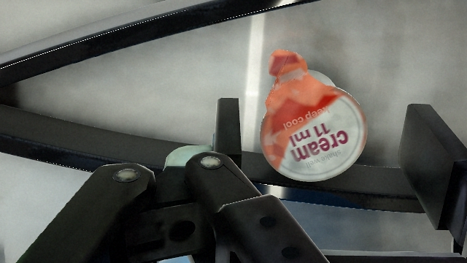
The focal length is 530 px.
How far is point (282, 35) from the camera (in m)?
0.19
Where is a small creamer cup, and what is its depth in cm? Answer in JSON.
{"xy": [309, 136], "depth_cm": 17.2}
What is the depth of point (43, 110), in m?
0.20
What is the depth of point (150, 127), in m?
0.20
